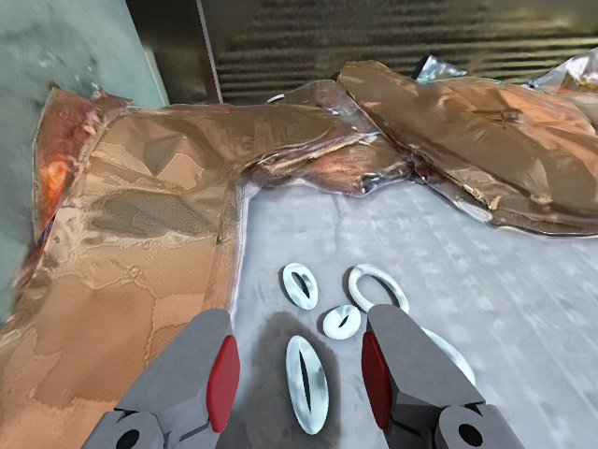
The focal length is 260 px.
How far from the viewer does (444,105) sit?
1.229 ft

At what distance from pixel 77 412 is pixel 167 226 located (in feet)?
0.438

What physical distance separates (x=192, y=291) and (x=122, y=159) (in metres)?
0.169

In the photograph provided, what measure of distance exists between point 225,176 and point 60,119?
0.491 ft

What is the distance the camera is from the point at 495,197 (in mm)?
256

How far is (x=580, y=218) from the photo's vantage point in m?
0.238

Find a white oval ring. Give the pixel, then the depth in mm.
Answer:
(315, 426), 137 mm

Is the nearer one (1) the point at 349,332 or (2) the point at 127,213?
(1) the point at 349,332

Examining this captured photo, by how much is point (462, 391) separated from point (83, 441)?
0.606 ft

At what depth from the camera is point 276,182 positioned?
1.026 feet

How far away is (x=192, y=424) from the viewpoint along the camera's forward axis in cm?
9.1

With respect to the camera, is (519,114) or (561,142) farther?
(519,114)

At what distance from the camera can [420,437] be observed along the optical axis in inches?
3.57

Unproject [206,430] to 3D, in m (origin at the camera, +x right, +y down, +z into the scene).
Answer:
(-0.035, 0.077, 0.096)

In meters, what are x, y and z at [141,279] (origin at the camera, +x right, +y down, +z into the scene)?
(-0.124, 0.043, 0.202)

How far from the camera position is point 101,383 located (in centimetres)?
15.5

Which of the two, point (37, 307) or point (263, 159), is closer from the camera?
point (37, 307)

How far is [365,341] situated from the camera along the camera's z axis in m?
0.116
